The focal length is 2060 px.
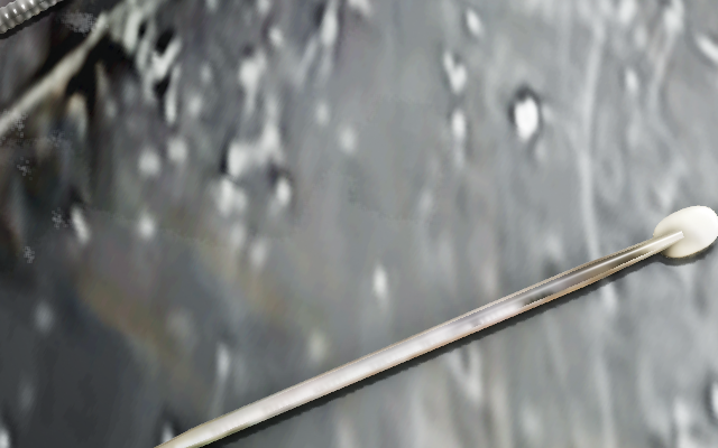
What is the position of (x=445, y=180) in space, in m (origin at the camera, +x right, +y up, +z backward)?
(0.018, 0.009, -0.438)

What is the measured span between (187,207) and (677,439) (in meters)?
0.115

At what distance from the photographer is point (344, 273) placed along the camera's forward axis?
1.438 feet

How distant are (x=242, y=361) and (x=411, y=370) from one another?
0.118 feet

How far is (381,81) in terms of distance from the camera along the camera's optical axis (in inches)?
17.45

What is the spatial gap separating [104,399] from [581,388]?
102 millimetres

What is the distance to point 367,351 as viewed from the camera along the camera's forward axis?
0.435 m

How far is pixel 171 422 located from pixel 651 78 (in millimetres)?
125

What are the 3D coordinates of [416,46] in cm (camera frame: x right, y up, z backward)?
(1.2, 3.8, -44.3)

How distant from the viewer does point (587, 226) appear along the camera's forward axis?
0.433 meters

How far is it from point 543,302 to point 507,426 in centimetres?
2.7

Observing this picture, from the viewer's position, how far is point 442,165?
439 mm

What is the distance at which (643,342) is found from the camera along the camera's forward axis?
42.8 centimetres

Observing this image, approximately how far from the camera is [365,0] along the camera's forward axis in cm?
44.6

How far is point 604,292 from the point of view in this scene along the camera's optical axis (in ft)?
1.411

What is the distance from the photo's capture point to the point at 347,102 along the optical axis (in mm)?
444

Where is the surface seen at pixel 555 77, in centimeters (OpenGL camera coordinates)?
(4.2, 3.1, -43.8)

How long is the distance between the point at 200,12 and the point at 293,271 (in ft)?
0.201
